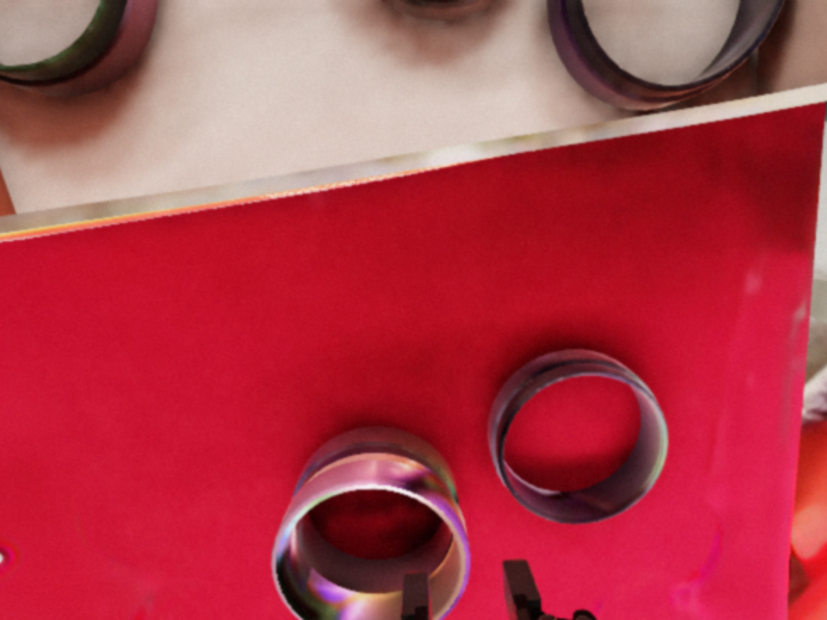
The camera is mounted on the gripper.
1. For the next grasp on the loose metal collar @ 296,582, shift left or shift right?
left
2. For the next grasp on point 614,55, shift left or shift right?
right
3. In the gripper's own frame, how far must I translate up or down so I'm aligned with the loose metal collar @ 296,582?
down by 0.7 inches
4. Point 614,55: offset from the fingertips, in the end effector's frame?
right by 2.2 inches; up by 6.9 inches; forward by 2.2 inches
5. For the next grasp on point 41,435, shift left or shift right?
left
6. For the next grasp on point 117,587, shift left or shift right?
left
